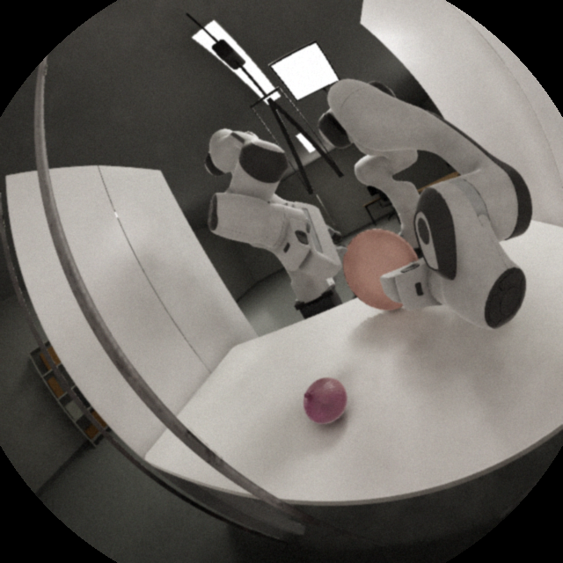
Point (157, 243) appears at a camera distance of 79.3 cm.
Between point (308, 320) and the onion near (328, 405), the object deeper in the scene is point (308, 320).
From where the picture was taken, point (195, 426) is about 46.4 cm away.
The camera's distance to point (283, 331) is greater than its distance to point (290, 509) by 59.0 cm.
